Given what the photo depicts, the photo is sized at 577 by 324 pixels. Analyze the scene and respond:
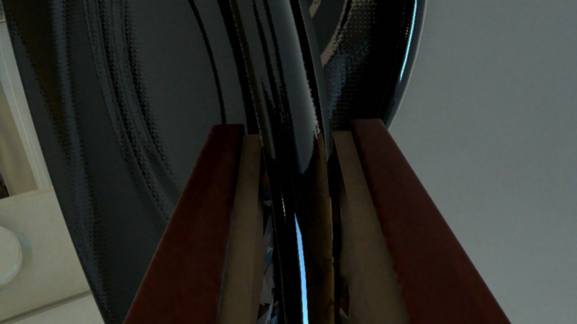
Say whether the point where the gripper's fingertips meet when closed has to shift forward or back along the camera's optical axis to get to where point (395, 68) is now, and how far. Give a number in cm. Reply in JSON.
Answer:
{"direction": "forward", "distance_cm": 5.1}

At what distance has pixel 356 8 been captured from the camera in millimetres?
148

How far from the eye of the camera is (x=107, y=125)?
0.161 meters

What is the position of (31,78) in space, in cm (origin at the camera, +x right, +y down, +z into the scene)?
(-7.4, -2.4, 17.5)

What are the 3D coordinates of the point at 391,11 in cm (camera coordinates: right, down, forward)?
(2.2, -3.2, 12.8)

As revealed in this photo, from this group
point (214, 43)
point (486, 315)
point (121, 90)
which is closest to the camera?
point (486, 315)

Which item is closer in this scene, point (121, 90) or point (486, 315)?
point (486, 315)

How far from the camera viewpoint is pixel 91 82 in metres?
0.161

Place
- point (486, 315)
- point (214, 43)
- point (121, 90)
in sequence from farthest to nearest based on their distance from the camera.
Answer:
1. point (121, 90)
2. point (214, 43)
3. point (486, 315)

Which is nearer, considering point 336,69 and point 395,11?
point 395,11

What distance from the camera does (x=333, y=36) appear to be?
0.530ft

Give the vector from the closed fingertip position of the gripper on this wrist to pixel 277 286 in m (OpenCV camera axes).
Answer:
(-0.003, 0.011, 0.014)

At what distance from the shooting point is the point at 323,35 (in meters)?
0.166

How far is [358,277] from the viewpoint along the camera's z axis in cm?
4.2

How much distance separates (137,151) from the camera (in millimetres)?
151

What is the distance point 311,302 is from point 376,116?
81 millimetres

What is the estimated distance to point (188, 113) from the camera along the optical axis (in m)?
0.117

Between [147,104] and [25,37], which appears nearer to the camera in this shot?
[147,104]

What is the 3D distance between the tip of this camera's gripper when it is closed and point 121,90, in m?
0.092

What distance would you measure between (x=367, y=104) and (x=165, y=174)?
4.9 centimetres

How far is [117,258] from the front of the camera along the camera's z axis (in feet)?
0.541

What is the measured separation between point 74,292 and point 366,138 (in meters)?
0.385

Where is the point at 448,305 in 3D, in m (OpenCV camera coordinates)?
(0.009, 0.009, 0.036)

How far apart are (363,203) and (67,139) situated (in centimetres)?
14.3

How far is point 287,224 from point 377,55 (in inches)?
3.63

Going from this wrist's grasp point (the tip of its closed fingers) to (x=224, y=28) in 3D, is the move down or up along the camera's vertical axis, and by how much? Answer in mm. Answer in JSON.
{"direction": "up", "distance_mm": 26}

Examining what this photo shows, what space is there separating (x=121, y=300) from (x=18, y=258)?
0.859ft
